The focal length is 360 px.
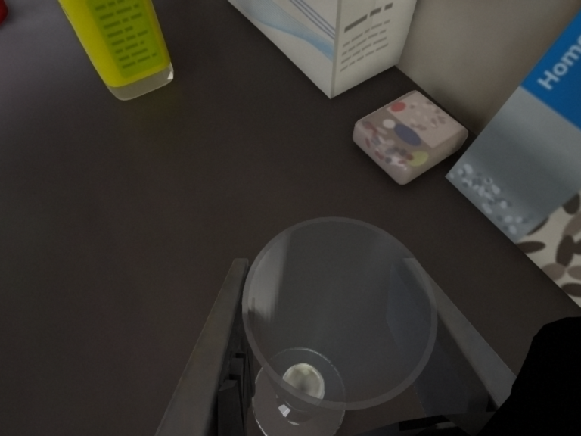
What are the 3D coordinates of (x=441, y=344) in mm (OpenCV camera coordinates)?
(28, 24, 68)

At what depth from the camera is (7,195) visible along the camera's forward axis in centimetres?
24.3

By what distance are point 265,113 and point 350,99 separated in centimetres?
6.9

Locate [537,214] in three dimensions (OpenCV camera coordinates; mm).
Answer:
(143, -2, 209)

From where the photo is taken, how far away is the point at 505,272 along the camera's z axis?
0.706 feet

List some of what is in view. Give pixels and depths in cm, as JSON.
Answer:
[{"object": "yellow bottle", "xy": [119, 45], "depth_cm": 24.8}, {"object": "small colourful box", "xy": [405, 157], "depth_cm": 23.3}, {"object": "clear tall footed glass", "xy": [316, 350], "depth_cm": 14.6}]

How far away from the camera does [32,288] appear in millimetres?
210

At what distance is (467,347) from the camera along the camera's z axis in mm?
66

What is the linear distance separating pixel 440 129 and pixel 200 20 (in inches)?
9.72

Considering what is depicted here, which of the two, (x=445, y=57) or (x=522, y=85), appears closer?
(x=522, y=85)

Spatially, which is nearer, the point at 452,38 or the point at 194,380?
the point at 194,380

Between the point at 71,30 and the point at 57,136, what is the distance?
134 millimetres

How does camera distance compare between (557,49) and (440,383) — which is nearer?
(440,383)

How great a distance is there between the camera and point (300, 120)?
0.28m

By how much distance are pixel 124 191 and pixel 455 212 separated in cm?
22.1

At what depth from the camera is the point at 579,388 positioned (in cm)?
1.4

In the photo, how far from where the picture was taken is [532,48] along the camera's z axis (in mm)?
211

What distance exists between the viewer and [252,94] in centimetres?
29.2
